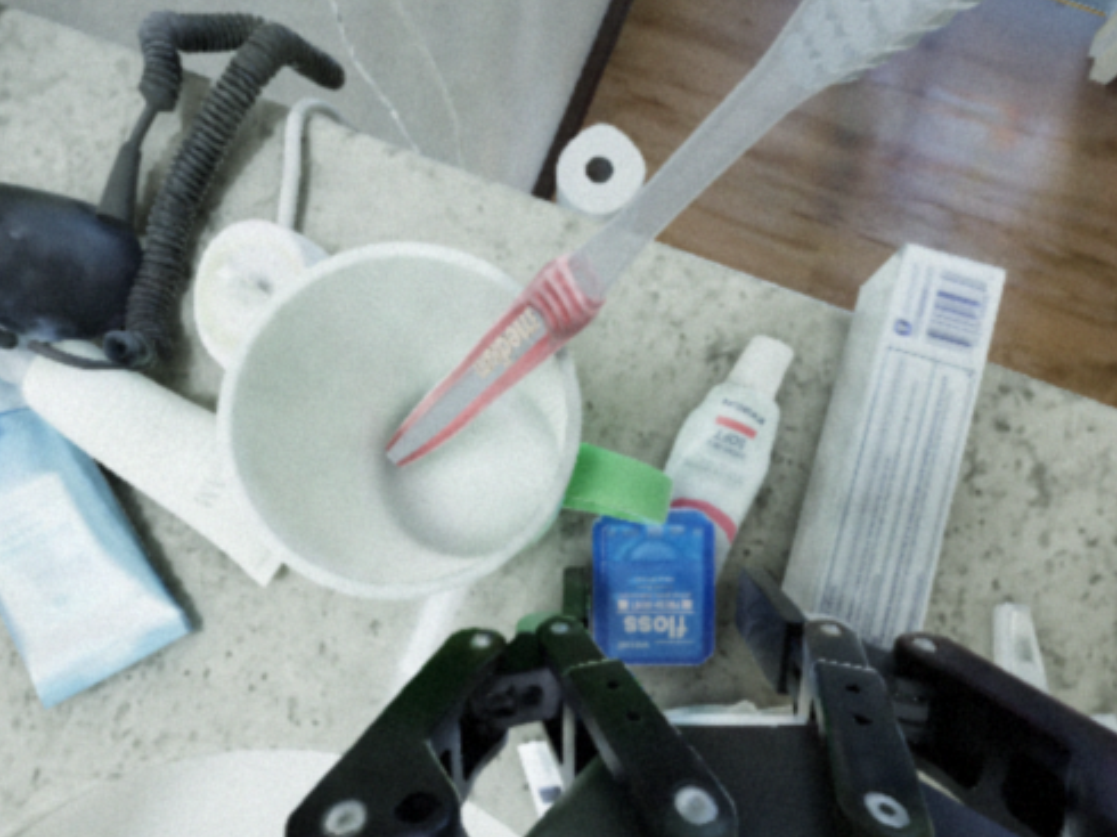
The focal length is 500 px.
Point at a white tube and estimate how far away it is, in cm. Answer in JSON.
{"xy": [76, 402], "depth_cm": 16.3}
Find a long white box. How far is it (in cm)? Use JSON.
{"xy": [871, 564], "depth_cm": 15.7}
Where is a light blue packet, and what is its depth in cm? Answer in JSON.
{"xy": [30, 557], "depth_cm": 17.1}
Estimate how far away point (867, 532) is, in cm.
15.8
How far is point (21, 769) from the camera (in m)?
0.183
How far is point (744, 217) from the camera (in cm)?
109.5
